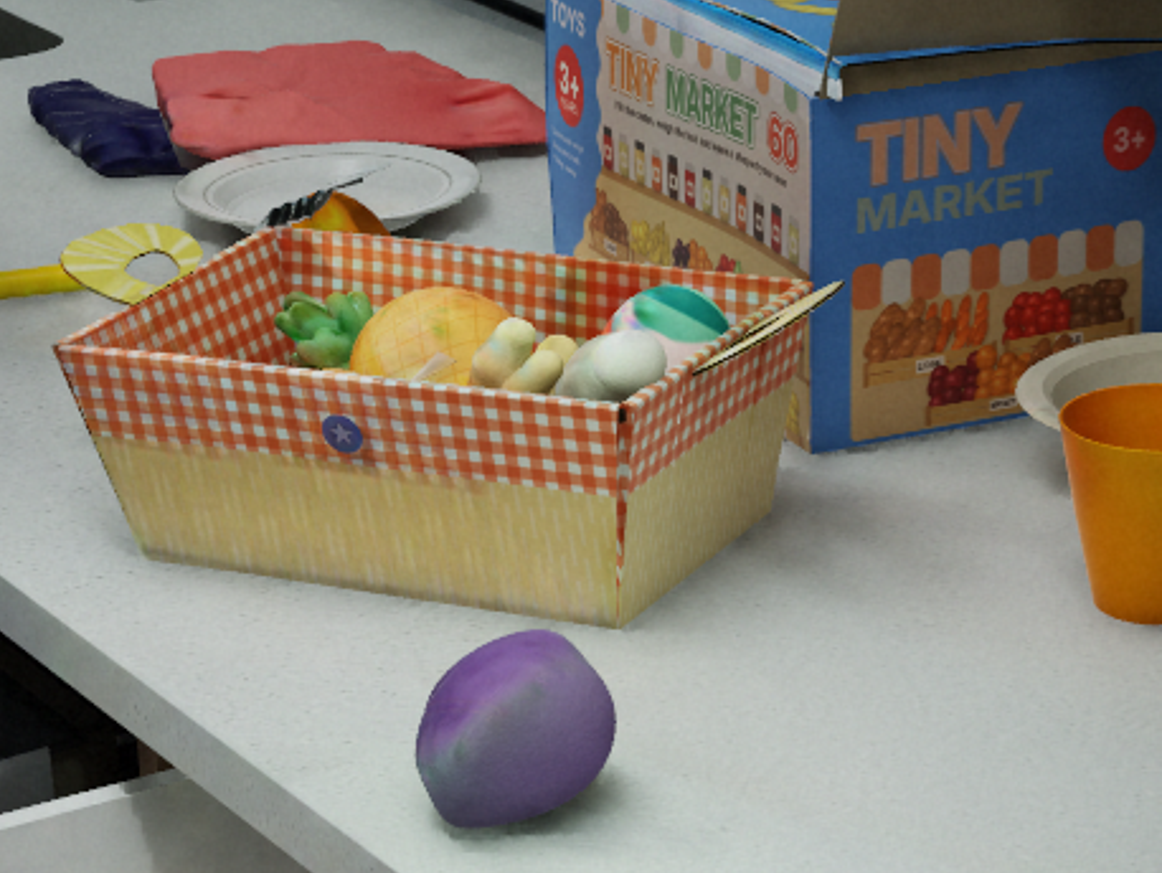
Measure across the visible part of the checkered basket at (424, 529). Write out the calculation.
True span ≈ 29.1 cm
Edge pixels: (71, 388), (778, 460)
Span in pixels = sqrt((778 - 71)^2 + (460 - 388)^2) = 711 px
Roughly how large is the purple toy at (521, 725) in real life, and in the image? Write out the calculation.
True span ≈ 7.3 cm
Edge pixels: (419, 776), (606, 683)
Span in pixels = sqrt((606 - 419)^2 + (776 - 683)^2) = 209 px
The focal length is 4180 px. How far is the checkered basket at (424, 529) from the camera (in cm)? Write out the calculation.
Depth = focal length * true span / span in pixels = 4180 * 29.1 / 711 = 171.1 cm
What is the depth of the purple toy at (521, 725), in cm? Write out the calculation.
Depth = focal length * true span / span in pixels = 4180 * 7.3 / 209 = 146.0 cm
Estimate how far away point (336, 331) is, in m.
1.776
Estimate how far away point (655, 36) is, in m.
1.890
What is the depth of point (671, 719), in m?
1.556
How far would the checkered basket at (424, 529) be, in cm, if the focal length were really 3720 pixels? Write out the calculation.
Depth = focal length * true span / span in pixels = 3720 * 29.1 / 711 = 152.3 cm
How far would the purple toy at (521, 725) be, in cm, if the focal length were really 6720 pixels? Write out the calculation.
Depth = focal length * true span / span in pixels = 6720 * 7.3 / 209 = 234.7 cm
